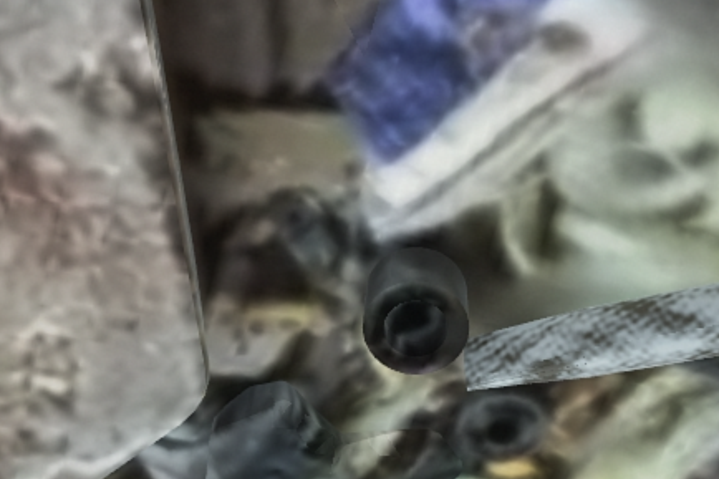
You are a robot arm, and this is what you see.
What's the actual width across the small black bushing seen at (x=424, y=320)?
2.4 centimetres
